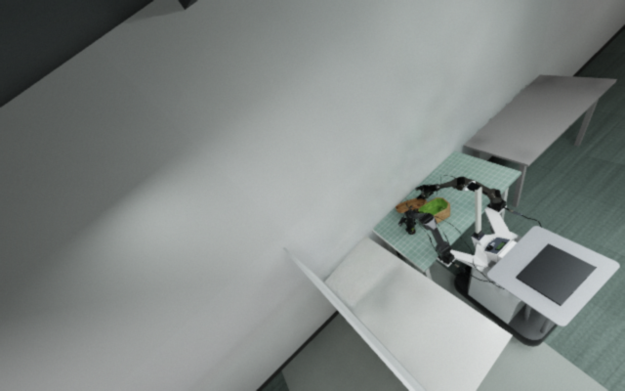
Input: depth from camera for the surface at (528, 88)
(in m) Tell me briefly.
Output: Around 2.51 meters.
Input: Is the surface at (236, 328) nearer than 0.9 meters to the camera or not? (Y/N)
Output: N.
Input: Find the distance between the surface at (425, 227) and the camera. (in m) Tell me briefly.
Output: 1.67 meters or so.
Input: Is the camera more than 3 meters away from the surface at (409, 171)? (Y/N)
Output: N.
